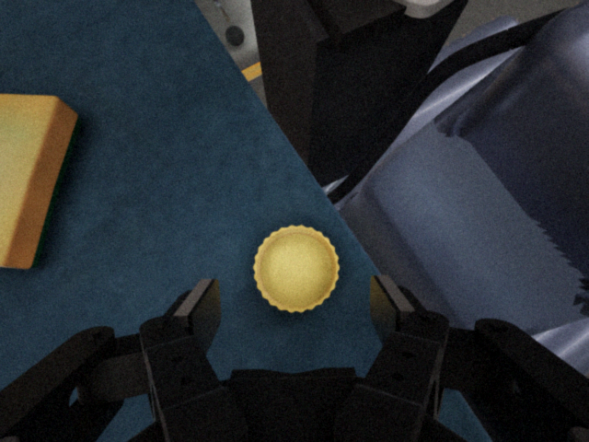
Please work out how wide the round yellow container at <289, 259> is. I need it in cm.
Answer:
4.6
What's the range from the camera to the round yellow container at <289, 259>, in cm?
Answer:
19.6
